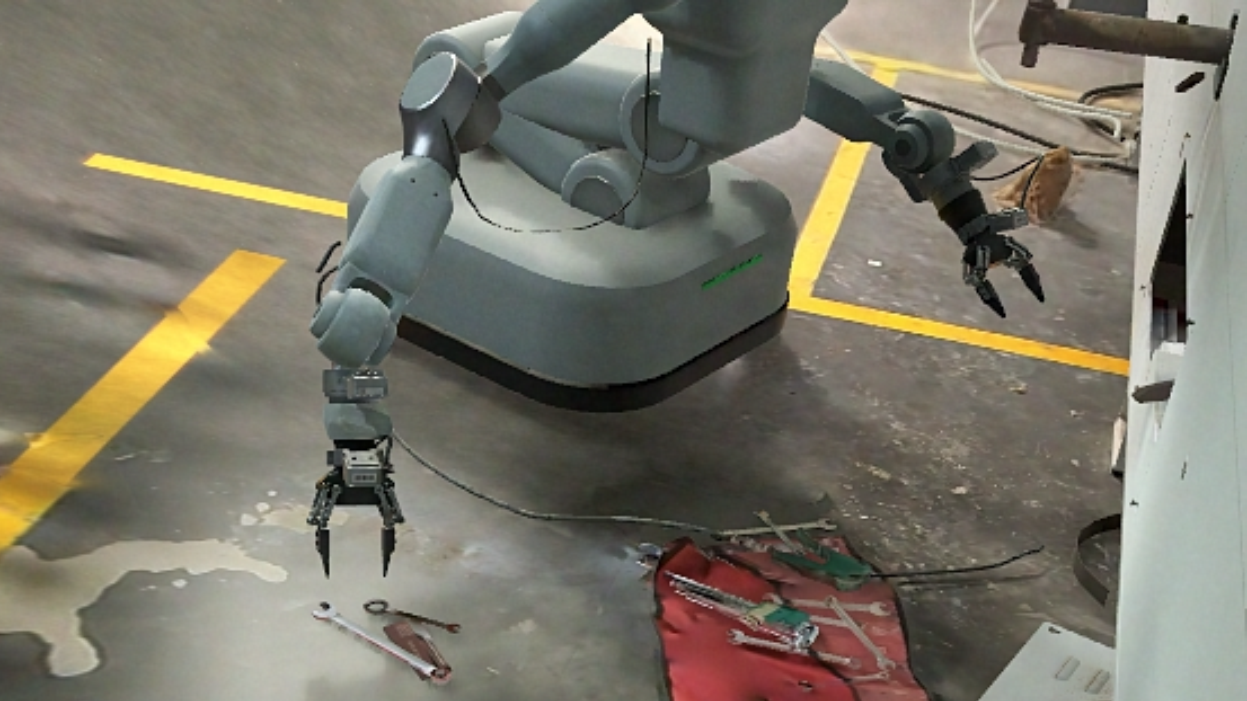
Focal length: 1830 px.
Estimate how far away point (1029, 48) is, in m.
2.454
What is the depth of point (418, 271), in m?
2.236
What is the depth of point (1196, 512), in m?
1.761
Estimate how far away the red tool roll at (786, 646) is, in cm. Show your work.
Actual span ≈ 32.1 cm
Edges: (656, 634), (910, 658)
Apparent span = √((910 - 656)² + (658 - 634)²) = 255 px
Distance from the camera = focal length × actual span / apparent span = 1830 × 32.1 / 255 = 230.4 cm
